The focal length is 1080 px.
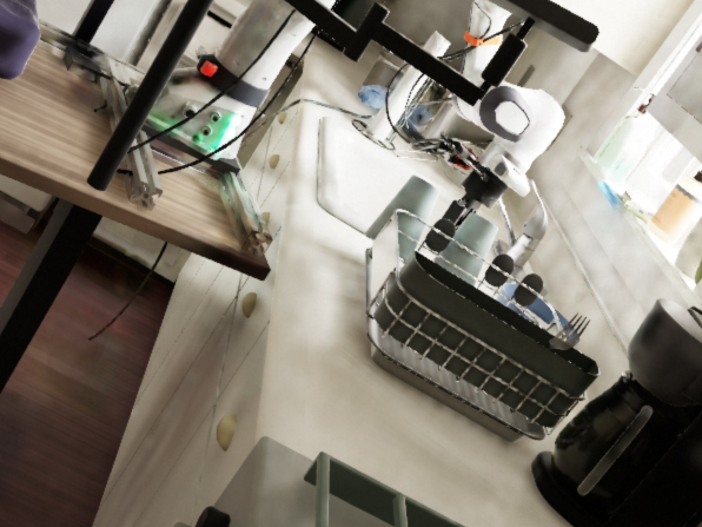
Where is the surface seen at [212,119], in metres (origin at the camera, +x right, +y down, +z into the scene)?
(-0.240, -0.249, 1.905)

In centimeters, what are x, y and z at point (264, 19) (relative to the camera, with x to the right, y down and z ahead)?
(-14.5, -41.0, 185.0)

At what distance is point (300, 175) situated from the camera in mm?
2049

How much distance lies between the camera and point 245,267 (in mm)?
1767

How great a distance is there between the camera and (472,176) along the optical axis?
203.8 cm

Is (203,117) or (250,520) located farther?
(203,117)

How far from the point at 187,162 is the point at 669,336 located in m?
0.948

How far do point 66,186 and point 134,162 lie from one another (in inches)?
5.80

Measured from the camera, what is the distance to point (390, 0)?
3677 mm

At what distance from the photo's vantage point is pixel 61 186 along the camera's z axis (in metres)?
1.610

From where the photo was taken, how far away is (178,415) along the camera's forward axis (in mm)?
1876

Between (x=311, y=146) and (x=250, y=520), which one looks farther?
(x=311, y=146)

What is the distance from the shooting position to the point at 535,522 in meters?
1.351

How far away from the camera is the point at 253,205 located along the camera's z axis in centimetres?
186.9

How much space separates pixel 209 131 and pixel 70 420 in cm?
101.1

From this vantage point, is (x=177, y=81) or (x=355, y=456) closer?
(x=355, y=456)

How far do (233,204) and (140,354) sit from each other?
1262mm
